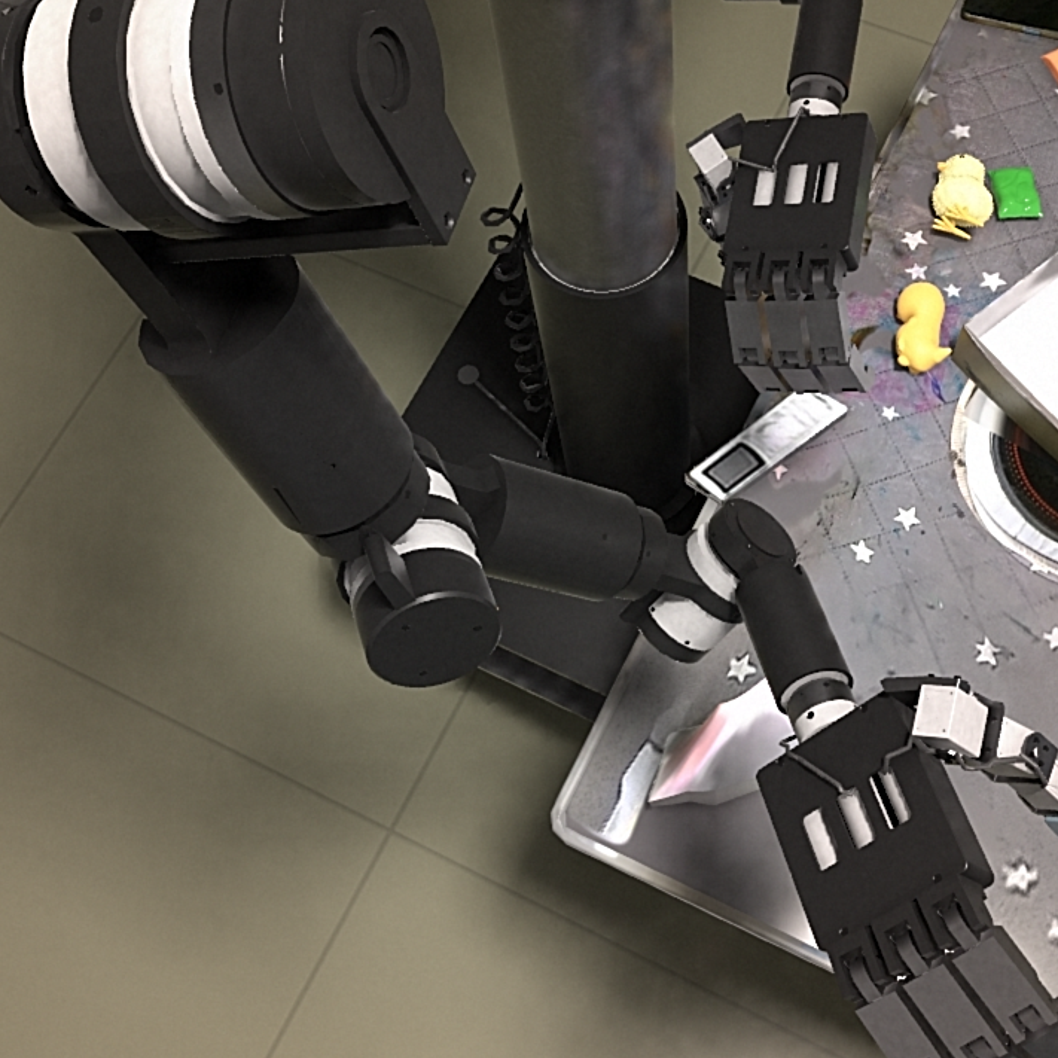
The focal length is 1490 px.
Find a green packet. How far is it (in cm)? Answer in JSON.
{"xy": [1021, 201], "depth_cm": 156.7}
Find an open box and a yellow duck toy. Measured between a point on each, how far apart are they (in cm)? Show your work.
Open box: pixel (1037, 354), depth ≈ 152.1 cm
Yellow duck toy: pixel (923, 302), depth ≈ 150.3 cm
Gap in the image plane ≈ 13.1 cm
Depth gap = 152.1 − 150.3 = 1.8 cm
Distance = √(gap in the image plane² + depth gap²) = √(13.1² + 1.8²) = 13.2 cm
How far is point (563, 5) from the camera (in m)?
1.020
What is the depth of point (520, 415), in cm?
191.8
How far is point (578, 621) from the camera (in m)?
1.808
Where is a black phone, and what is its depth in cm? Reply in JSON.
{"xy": [1034, 11], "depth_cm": 167.3}
